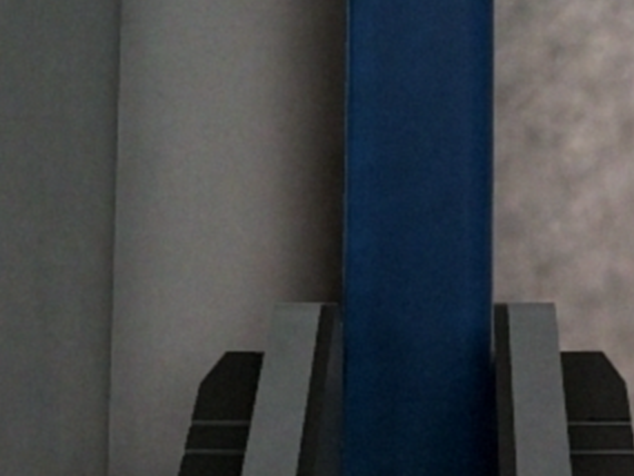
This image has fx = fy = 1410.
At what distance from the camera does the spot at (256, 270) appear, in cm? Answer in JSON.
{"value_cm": 19.0}
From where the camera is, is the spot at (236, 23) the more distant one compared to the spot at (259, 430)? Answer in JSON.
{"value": true}
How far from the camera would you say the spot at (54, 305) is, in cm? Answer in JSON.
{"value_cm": 15.3}
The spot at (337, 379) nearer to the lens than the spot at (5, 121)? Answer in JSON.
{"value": false}
